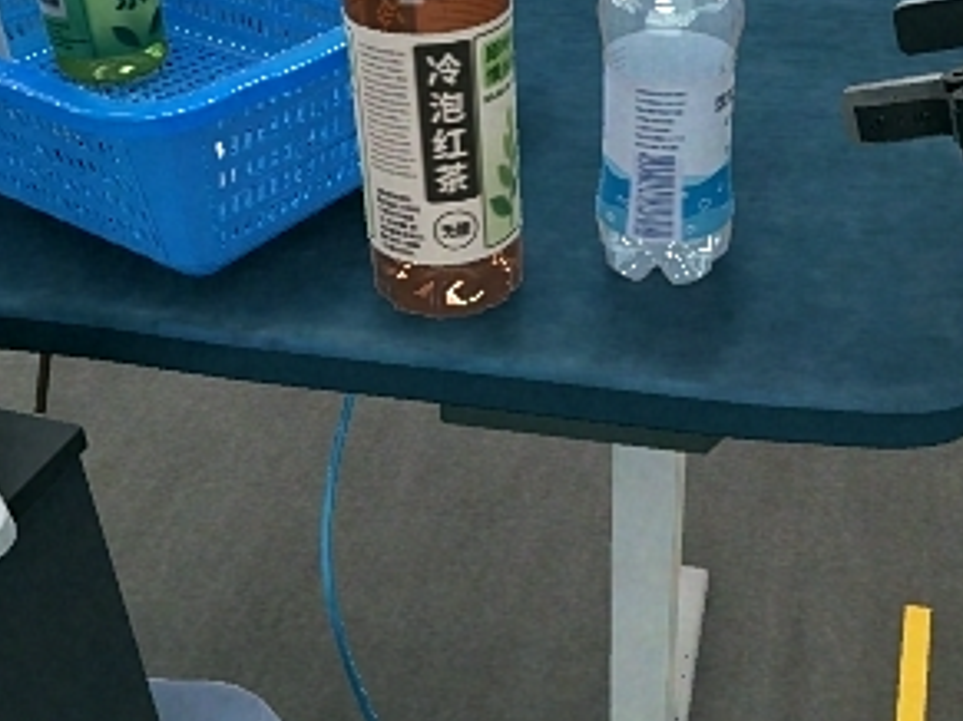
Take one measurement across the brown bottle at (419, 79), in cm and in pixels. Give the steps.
True span: about 6.4 cm
Edge pixels: (350, 83), (512, 75)
Apparent span = sqrt((512 - 350)^2 + (83 - 75)^2) = 162 px
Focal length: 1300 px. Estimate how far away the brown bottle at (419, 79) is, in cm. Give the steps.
Depth = focal length * true span / apparent span = 1300 * 6.4 / 162 = 51.4 cm
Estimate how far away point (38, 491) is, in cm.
47.6
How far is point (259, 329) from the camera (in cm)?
56.2
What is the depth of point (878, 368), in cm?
53.6
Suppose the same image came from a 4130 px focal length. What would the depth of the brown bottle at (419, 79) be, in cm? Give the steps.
Depth = focal length * true span / apparent span = 4130 * 6.4 / 162 = 163.2 cm
